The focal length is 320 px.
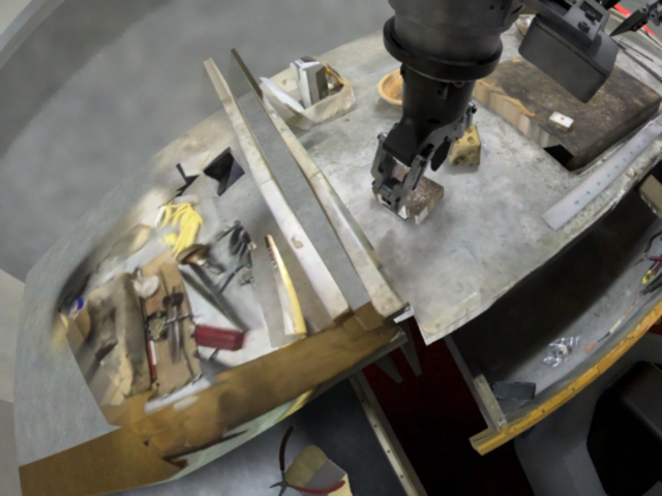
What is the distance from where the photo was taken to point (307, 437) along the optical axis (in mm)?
455

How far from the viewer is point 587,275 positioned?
1.413 ft

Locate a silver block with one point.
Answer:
(314, 92)

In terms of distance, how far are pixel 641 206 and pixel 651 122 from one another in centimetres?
24.1

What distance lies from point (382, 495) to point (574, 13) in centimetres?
56.2

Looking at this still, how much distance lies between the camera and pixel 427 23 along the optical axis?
119 mm

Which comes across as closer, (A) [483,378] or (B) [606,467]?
(A) [483,378]

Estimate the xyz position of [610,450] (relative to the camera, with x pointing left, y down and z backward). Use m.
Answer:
(-0.619, 0.448, -0.404)

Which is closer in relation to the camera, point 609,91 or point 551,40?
point 551,40

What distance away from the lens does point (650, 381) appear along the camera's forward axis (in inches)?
15.00

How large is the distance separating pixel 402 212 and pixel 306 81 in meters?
0.247

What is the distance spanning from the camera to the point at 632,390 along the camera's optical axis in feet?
1.312

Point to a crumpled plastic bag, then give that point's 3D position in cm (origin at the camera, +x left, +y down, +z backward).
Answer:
(561,345), at (-36.4, 15.5, -39.5)

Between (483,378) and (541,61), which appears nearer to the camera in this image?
(541,61)

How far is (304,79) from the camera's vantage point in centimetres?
42.1

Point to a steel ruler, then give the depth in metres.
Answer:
[648, 136], 0.279 metres

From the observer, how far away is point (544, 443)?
0.511 metres

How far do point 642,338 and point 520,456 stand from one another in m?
0.440

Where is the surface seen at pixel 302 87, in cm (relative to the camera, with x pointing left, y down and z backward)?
(4.3, -24.5, -44.1)

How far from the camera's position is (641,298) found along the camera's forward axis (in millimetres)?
370
